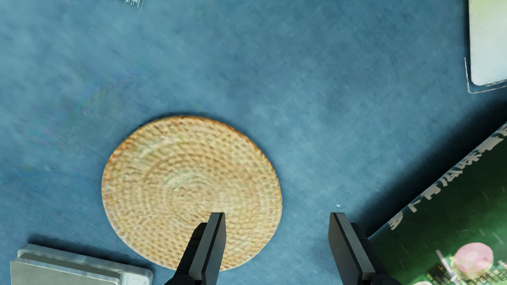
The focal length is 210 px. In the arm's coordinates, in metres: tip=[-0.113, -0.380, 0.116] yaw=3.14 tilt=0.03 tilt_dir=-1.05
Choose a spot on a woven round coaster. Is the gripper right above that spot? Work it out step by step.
Woven round coaster: pixel (154, 211)
Where the gripper would land: (274, 169)
Offset right in the picture ≈ -0.109 m
Offset up in the picture ≈ -0.039 m
Picture right, in the arm's axes = (cos(yaw), sin(yaw)) = (cos(3.14), sin(3.14)) = (-1.000, 0.002)
Picture up, in the arm's axes = (-sin(yaw), cos(yaw)) = (-0.002, -1.000)
Move = offset right × picture right + offset up × picture up = -0.109 × (-1.000, 0.002) + (-0.039) × (-0.002, -1.000) = (0.109, 0.039) m
Goal = tip + move = (-0.113, -0.380) + (0.109, 0.039) = (-0.004, -0.341) m
Length of the move = √(0.109² + 0.039²) = 0.116 m
Lined up (within 0.02 m)? 0.116 ≥ 0.02, so no
